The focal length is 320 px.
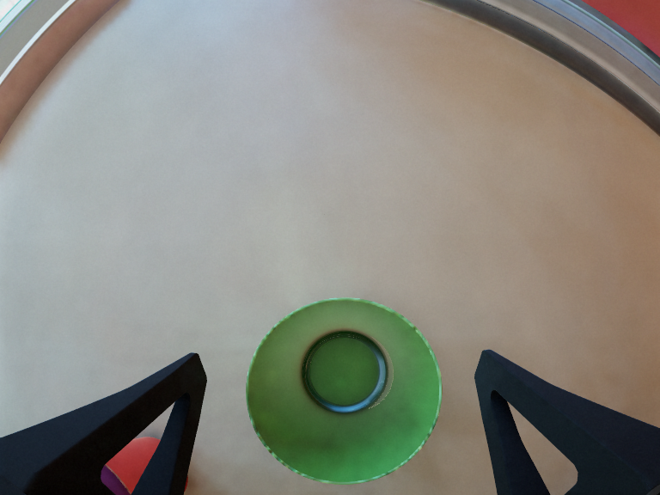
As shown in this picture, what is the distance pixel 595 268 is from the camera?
21.9 cm

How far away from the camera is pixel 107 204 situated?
25.3 cm

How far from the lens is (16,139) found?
29.5 centimetres

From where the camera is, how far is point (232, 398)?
0.207 meters

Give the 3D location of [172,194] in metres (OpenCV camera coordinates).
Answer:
(-0.134, -0.045, 0.251)

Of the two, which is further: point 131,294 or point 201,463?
point 131,294

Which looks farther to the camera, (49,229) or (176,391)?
(49,229)

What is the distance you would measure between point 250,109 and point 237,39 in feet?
0.384

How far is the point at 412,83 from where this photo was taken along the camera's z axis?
0.895 ft

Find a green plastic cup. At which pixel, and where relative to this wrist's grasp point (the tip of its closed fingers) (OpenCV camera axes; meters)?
(333, 384), offset (-0.001, 0.045, 0.088)

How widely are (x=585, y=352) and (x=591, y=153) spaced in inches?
7.90

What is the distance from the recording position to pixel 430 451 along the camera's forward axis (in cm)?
19.1

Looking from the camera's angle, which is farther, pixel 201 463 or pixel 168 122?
pixel 168 122

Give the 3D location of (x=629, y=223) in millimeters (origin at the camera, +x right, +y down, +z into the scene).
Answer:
(304, -25, 228)

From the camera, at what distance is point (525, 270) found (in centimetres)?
22.3

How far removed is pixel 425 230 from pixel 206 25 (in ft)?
1.161

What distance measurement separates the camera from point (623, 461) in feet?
0.104

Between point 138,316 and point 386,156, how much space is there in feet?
0.782
